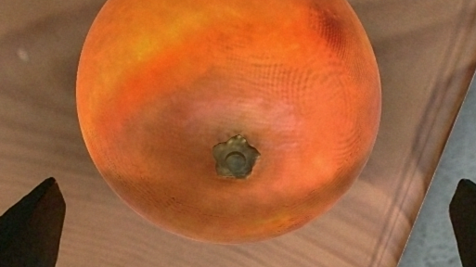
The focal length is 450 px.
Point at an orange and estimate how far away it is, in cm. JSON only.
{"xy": [178, 69], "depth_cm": 7.9}
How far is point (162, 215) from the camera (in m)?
0.094
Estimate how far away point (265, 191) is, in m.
0.088
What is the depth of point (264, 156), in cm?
8.4
